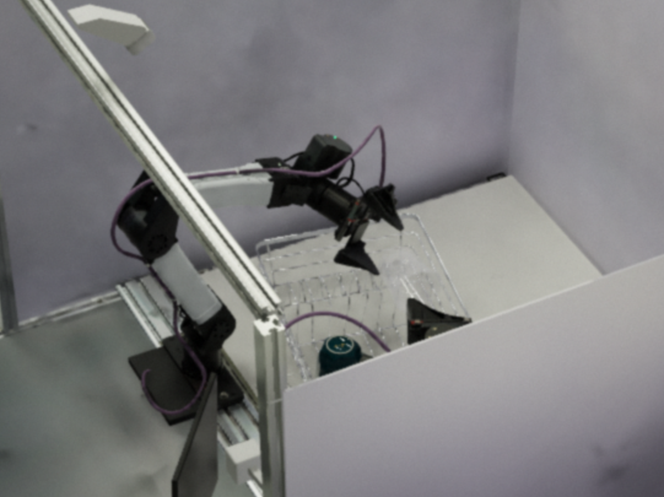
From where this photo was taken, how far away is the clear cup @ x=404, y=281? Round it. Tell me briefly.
I'd estimate 389 centimeters.

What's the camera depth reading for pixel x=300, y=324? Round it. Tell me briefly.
Looks like 431 centimeters.

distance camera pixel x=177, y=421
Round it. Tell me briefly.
410 centimeters, roughly.

